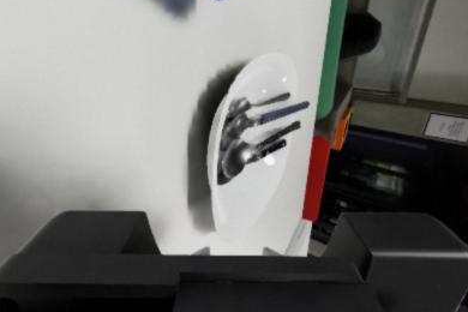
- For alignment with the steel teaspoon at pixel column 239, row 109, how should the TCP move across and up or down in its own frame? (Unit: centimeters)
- right: 0.5 cm; up: 4.2 cm
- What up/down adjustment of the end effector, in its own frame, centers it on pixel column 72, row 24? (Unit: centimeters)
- up: 13.1 cm
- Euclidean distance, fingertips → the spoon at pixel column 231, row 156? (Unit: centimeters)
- approximately 13.5 cm
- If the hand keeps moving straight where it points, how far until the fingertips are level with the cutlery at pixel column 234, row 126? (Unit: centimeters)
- approximately 15.0 cm
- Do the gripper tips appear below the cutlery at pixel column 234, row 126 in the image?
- yes
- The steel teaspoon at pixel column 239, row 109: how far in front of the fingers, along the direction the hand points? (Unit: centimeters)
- approximately 15.6 cm
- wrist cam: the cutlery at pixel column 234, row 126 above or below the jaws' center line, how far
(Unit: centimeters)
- up: 2.3 cm
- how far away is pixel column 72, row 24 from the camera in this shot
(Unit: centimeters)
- approximately 12.3 cm
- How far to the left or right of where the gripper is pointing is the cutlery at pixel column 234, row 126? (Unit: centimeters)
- left: 0.1 cm
